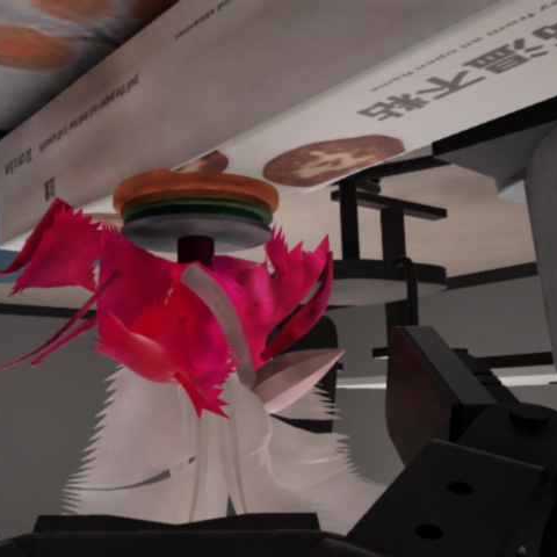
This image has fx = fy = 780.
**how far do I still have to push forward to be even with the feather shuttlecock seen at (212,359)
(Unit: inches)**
2.1 inches

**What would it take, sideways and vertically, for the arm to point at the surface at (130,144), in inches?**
0.7 inches left, 1.4 inches up

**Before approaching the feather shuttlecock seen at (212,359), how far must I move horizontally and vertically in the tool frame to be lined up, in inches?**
0.2 inches right, 0.7 inches down

